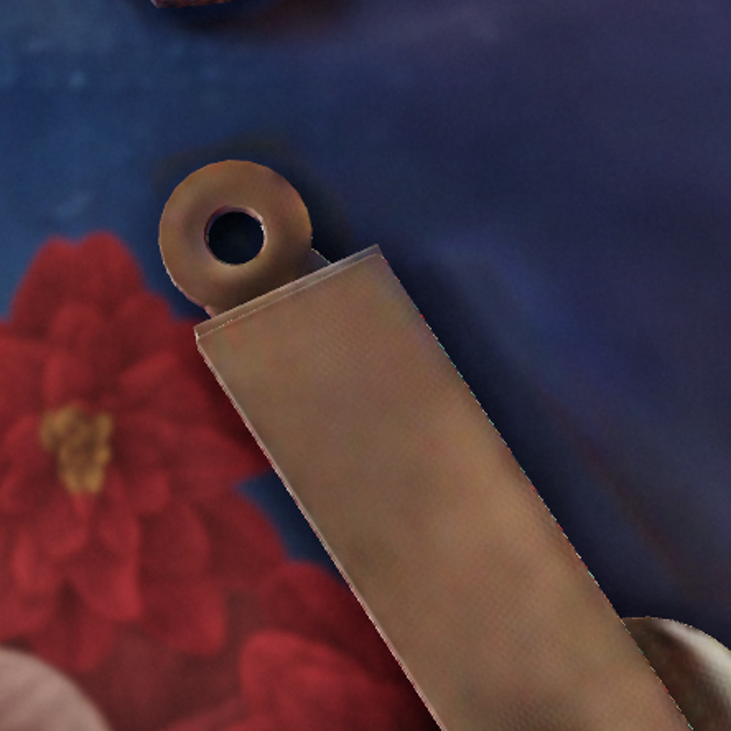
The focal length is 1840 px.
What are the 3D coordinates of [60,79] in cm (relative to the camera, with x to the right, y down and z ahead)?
(-3.6, -3.4, 22.5)

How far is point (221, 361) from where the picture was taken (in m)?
0.21

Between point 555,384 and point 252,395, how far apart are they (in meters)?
0.04

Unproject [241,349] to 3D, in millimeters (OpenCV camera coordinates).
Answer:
(-14, -2, 209)

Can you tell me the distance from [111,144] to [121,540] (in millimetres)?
48

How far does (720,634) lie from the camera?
21.5 cm

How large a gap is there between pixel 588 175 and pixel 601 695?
2.59 inches

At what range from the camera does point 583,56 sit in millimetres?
228

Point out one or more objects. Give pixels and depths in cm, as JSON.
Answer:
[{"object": "flat rusty strap", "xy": [473, 545], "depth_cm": 20.0}]

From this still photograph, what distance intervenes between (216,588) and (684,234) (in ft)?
0.23

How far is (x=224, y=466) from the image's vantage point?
0.22 metres

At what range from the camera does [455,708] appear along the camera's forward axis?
193mm

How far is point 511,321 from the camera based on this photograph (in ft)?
0.73

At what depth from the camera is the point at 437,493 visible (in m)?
0.20

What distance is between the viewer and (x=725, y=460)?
0.22 m
